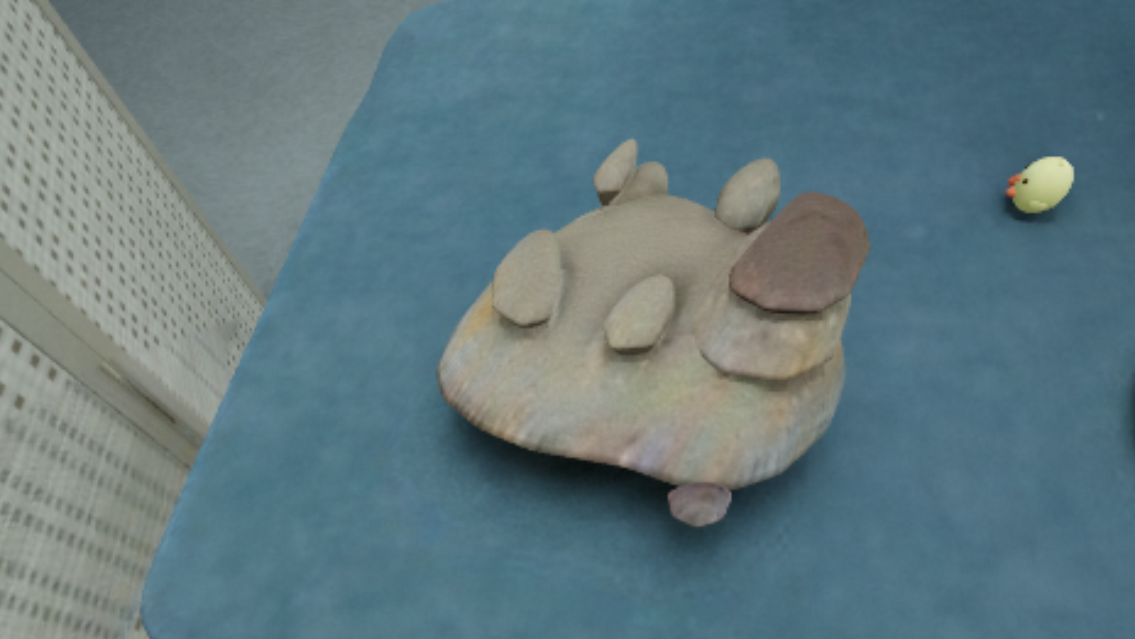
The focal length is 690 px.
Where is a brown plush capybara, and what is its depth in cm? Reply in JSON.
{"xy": [644, 351], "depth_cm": 36.6}
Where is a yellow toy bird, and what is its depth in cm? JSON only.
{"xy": [1033, 194], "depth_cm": 45.9}
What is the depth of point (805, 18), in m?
0.63
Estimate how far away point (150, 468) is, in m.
0.68
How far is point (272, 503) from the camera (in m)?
0.47
